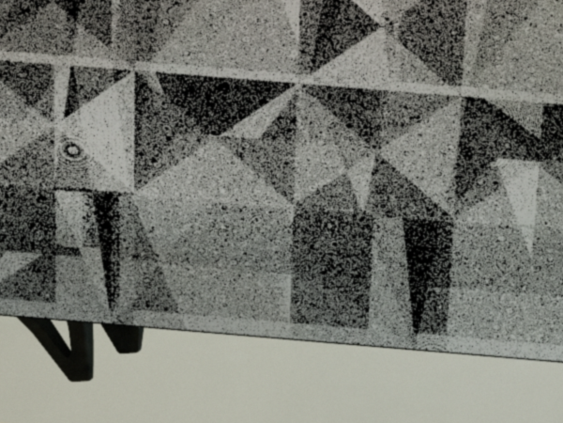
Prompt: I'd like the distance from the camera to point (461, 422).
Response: 3.52 metres

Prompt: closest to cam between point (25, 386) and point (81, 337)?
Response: point (81, 337)

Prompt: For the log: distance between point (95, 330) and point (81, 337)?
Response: 1.74 metres

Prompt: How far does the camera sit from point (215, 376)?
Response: 3.52 metres

